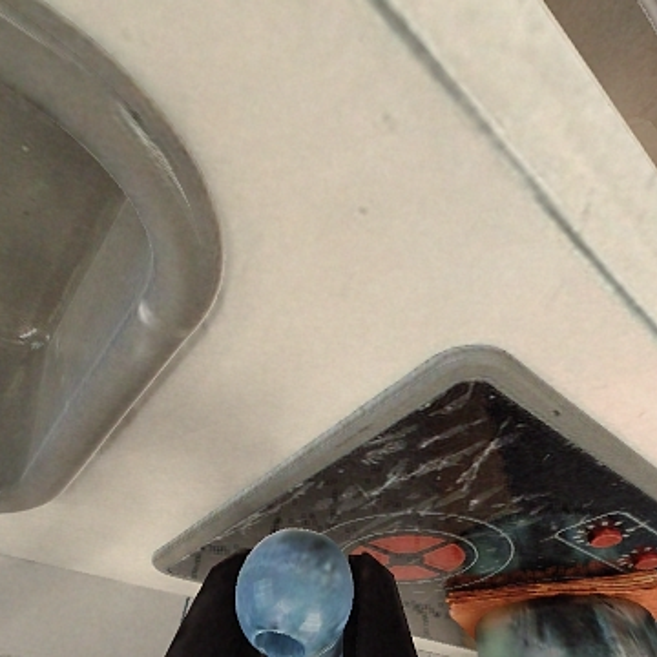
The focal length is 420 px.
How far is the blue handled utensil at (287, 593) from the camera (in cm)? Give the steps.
True size ≈ 2.2 cm
Endpoints: (235, 593), (353, 593)
Size in the image = 353 - 235 = 118 px
Depth = focal length · true size / size in the image = 420 · 2.2 / 118 = 7.8 cm
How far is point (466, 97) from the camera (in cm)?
6.7
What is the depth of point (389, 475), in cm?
13.8
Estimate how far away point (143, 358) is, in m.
0.099
